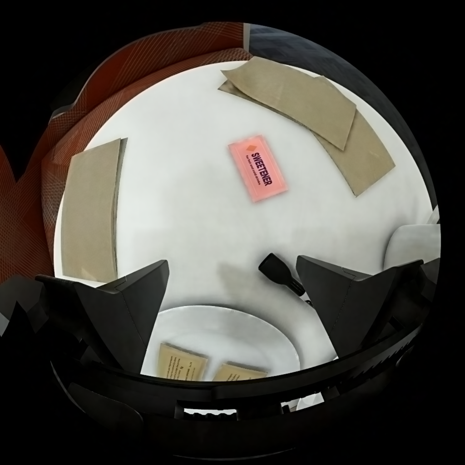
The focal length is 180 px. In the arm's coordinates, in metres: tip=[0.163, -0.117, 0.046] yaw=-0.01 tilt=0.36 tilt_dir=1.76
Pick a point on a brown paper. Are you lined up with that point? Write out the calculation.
Brown paper: at (96, 168)
Where the gripper would land: (234, 260)
Offset right in the picture ≈ -0.161 m
Offset up in the picture ≈ 0.105 m
Picture right, in the arm's axes = (cos(yaw), sin(yaw)) = (cos(-0.01), sin(-0.01)) = (1.000, -0.010)
Picture up, in the arm's axes = (-sin(yaw), cos(yaw)) = (0.010, 1.000)
Move = offset right × picture right + offset up × picture up = -0.161 × (1.000, -0.010) + 0.105 × (0.010, 1.000) = (-0.160, 0.107) m
Target = tip + move = (0.163, -0.117) + (-0.160, 0.107) = (0.003, -0.010) m
Length of the move = √((-0.160)² + 0.107²) = 0.192 m
Lined up (within 0.02 m)? 0.192 ≥ 0.02, so no
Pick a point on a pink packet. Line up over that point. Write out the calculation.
Pink packet: at (247, 152)
Where the gripper would land: (234, 260)
Offset right in the picture ≈ 0.015 m
Offset up in the picture ≈ 0.098 m
Picture right, in the arm's axes = (cos(yaw), sin(yaw)) = (cos(-0.01), sin(-0.01)) = (1.000, -0.010)
Picture up, in the arm's axes = (-sin(yaw), cos(yaw)) = (0.010, 1.000)
Move = offset right × picture right + offset up × picture up = 0.015 × (1.000, -0.010) + 0.098 × (0.010, 1.000) = (0.016, 0.098) m
Target = tip + move = (0.163, -0.117) + (0.016, 0.098) = (0.179, -0.019) m
Length of the move = √(0.016² + 0.098²) = 0.099 m
Lined up before moving (within 0.02 m)? 0.099 ≥ 0.02, so no
